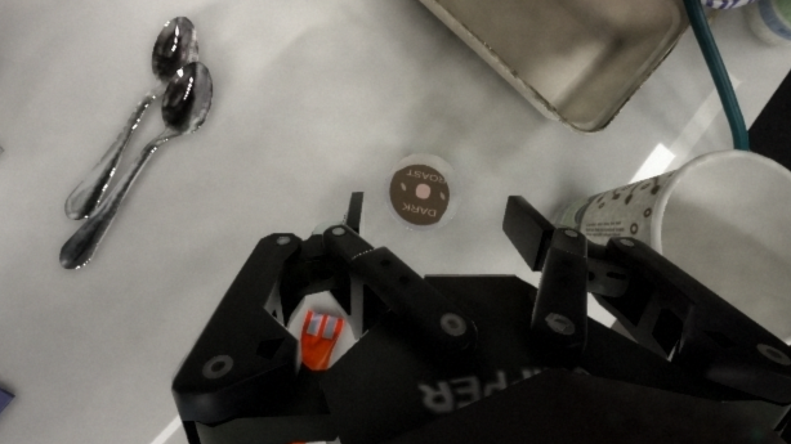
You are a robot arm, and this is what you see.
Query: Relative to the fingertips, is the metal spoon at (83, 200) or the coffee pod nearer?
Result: The coffee pod.
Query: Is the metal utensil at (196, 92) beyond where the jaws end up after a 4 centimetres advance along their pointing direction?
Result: Yes.
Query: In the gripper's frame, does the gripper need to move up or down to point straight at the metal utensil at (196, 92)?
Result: Up.
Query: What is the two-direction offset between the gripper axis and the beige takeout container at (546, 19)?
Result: Right: 12.1 centimetres, then up: 10.6 centimetres.
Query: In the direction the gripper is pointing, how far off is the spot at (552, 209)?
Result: 6.4 centimetres.
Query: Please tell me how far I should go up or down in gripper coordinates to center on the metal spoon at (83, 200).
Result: Down: 1.9 centimetres.
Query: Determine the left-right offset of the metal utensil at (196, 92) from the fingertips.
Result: Left: 16.6 centimetres.
